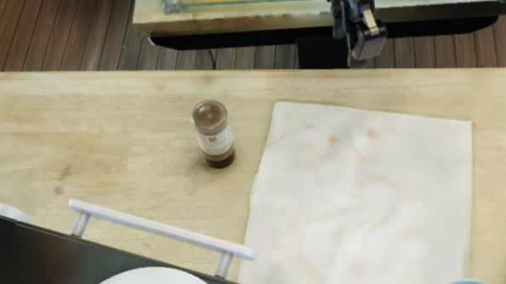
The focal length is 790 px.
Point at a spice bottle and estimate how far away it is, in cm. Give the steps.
Pixel: (222, 139)
Endpoints: (196, 134), (230, 126)
Size in the image = √((230 - 196)² + (134 - 126)²) = 35 px
Real size ≈ 4.3 cm
Distance = focal length × real size / size in the image = 790 × 4.3 / 35 = 97.1 cm
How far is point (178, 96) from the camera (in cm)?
111.8
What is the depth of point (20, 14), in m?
2.444
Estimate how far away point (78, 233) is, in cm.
78.3
